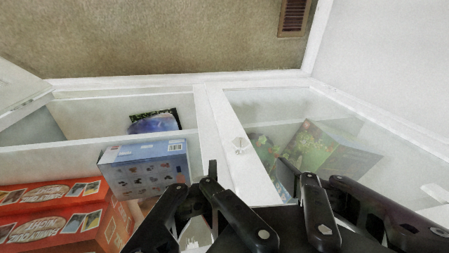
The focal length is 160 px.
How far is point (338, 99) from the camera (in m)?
0.571
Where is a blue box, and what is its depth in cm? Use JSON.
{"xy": [156, 164], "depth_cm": 39.0}
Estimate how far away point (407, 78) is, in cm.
44.0
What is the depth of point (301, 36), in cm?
74.8
